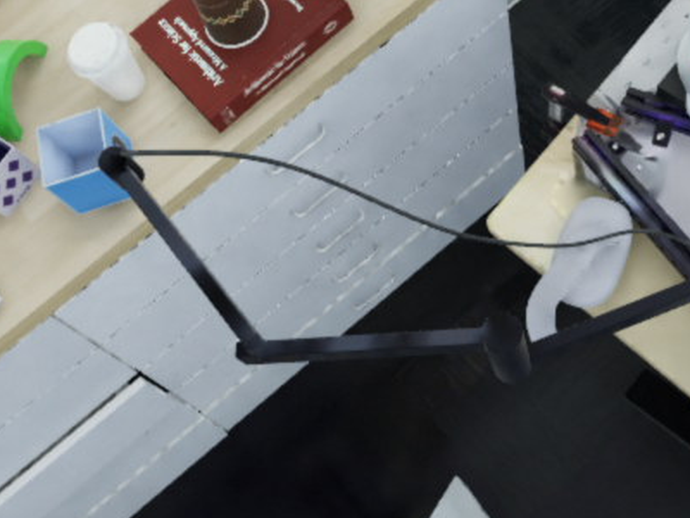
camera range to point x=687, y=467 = 1.87 metres
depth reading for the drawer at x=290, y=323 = 1.83 metres
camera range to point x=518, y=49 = 2.27 metres
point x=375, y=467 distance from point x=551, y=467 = 0.35 metres
